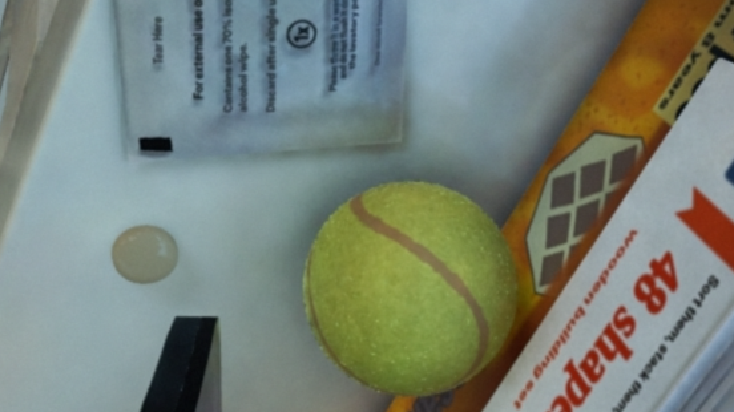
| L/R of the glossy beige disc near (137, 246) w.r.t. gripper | Left |
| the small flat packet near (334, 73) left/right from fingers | Left by 0.023 meters |
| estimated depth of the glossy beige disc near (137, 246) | 0.290 meters |
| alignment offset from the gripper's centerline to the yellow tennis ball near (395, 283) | Left by 0.007 meters; down by 0.027 meters |
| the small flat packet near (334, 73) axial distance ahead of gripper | 0.125 meters |
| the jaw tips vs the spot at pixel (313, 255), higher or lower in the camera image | Lower |
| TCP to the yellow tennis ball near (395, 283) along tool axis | 0.086 meters |
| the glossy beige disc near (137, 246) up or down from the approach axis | Down |
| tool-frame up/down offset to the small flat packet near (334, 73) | Up by 0.021 meters |
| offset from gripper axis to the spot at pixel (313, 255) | Left by 0.029 meters; down by 0.028 meters |
